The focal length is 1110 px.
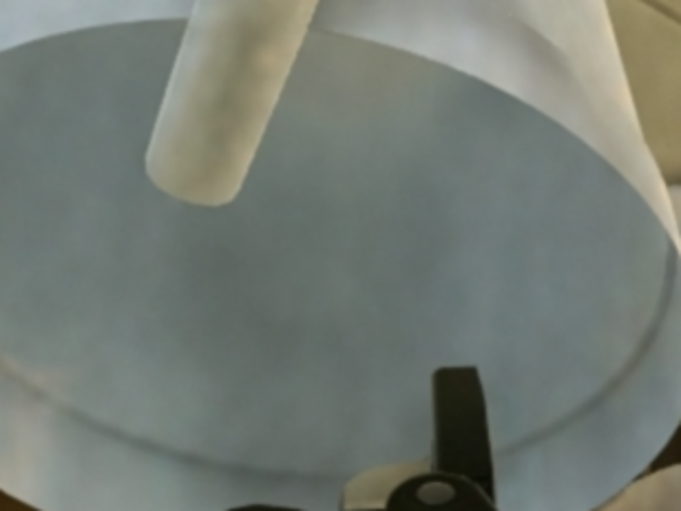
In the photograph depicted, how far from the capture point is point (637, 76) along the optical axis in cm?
38.2

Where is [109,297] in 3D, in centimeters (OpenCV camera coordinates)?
(-5.3, 1.0, 26.1)

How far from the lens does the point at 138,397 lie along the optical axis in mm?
251

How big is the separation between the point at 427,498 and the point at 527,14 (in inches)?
3.30

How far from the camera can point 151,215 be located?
285 mm

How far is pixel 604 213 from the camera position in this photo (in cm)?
24.4

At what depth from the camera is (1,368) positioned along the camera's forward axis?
230 millimetres

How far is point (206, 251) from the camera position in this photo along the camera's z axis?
288mm

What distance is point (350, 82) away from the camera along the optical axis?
351 mm

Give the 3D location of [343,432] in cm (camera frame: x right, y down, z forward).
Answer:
(0.1, 4.1, 25.7)

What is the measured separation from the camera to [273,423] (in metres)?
0.258

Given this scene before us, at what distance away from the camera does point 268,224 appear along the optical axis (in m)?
0.302

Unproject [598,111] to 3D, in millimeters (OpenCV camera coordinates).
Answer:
(38, -21, 162)
